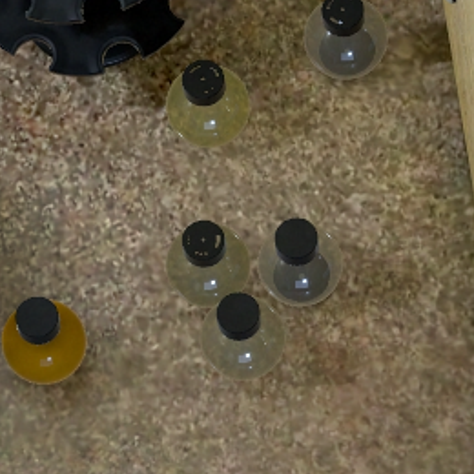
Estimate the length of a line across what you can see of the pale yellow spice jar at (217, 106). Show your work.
True size ≈ 8.1 cm
Edges: (165, 106), (249, 106)
Size in the image = 249 − 165 = 84 px
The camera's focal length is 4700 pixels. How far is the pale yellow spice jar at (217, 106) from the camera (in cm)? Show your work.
Distance from the camera = focal length × true size / size in the image = 4700 × 8.1 / 84 = 453.2 cm
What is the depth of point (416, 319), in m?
4.50
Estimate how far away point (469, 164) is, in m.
4.55
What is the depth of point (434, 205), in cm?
453.7
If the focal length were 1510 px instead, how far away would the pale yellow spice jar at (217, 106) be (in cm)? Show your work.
Distance from the camera = focal length × true size / size in the image = 1510 × 8.1 / 84 = 145.6 cm
